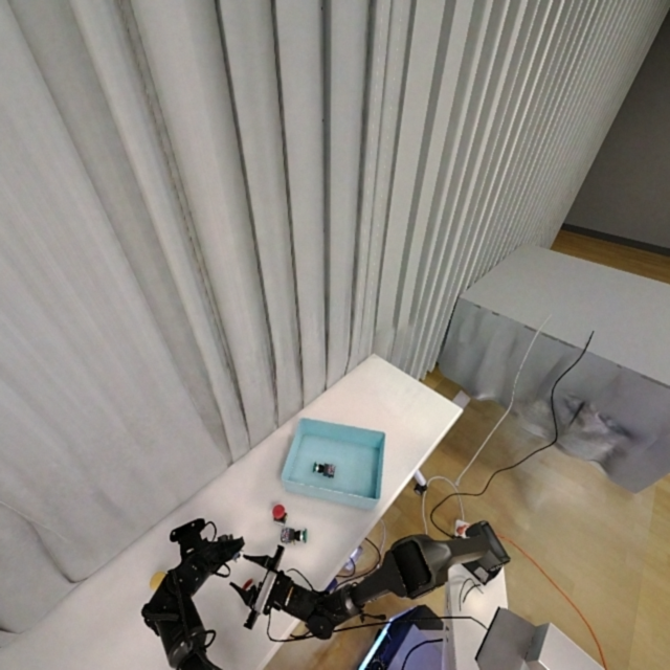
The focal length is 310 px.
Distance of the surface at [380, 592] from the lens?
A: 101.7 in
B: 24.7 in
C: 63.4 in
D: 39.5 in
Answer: B: 24.7 in
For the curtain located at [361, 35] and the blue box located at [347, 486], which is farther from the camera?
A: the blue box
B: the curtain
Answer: A: the blue box
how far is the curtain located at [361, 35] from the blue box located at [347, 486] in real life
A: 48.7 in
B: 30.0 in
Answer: A: 48.7 in
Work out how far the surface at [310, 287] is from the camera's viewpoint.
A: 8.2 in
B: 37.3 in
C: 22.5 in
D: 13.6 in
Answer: B: 37.3 in
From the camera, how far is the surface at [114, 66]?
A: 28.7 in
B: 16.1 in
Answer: B: 16.1 in
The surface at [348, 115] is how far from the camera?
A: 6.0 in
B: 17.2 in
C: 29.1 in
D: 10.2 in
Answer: C: 29.1 in
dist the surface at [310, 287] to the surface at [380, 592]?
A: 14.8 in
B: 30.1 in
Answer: B: 30.1 in
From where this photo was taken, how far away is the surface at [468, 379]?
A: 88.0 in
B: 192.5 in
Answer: A: 88.0 in
